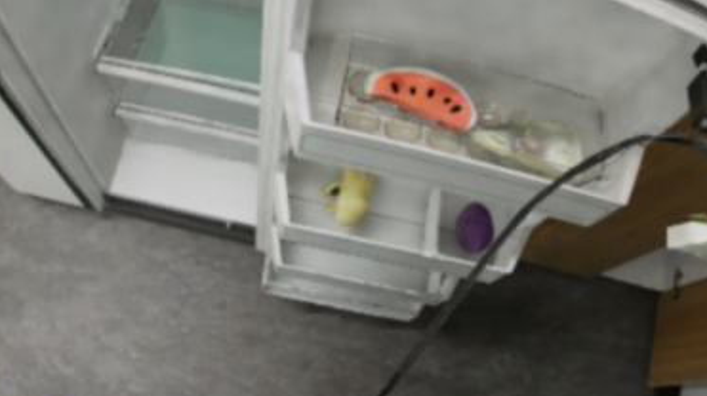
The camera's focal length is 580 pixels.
Need the plush watermelon slice's length. I need it in m. No need to be exact. Leave out the unit.
0.12

In this picture, how far from the camera is the plush watermelon slice? I need it in m. No need to be exact. Leave out the unit.
0.63

